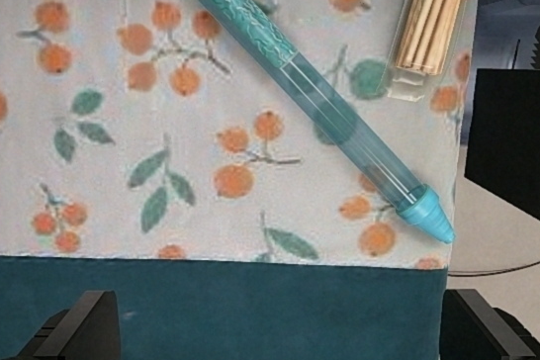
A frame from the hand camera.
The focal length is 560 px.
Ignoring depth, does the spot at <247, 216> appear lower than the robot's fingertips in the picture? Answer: No
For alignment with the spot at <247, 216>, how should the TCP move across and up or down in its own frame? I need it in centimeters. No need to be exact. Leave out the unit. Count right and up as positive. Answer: -2, -5
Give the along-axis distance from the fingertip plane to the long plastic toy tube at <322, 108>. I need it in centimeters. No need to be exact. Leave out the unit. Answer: 25
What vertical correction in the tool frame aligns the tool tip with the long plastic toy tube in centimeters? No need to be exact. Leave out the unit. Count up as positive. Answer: 4
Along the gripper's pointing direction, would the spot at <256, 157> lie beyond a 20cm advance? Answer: Yes
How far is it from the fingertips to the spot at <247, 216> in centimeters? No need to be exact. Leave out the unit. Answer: 29
